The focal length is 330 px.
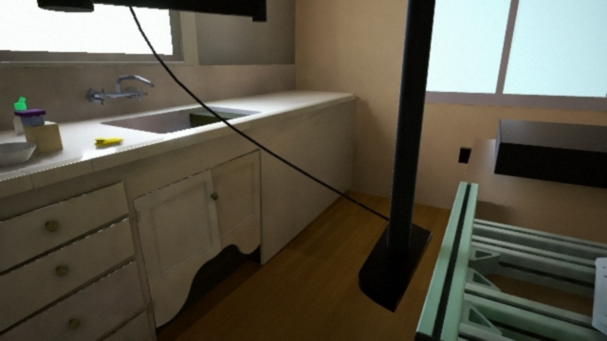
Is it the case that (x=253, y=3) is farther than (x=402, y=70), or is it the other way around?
(x=253, y=3)

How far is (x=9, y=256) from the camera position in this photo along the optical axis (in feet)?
2.755

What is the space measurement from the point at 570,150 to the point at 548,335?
0.659 meters

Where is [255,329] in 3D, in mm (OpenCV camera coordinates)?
(-223, 741, 1554)

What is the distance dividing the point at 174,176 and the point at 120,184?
222 mm

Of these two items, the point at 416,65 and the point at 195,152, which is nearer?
the point at 416,65

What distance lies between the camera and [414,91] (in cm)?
43.9

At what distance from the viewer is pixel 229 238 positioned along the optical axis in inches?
65.46

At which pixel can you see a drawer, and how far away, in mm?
[66, 275], 974 mm

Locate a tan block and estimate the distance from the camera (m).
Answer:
(38, 134), 0.980 m

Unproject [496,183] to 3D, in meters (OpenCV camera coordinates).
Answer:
(0.490, 0.032, 0.845)

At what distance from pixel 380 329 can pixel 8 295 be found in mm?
1386

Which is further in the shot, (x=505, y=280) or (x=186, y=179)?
(x=186, y=179)

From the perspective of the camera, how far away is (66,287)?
3.216 feet

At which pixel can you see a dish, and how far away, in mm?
[10,156], 888 mm

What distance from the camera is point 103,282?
1.083 meters

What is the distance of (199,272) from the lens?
158.4cm

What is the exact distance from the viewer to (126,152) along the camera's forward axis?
1.059m

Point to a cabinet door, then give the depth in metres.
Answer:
(232, 192), 1.641 metres

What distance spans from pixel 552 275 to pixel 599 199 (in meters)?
0.446

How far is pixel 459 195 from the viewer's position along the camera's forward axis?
67.1 cm
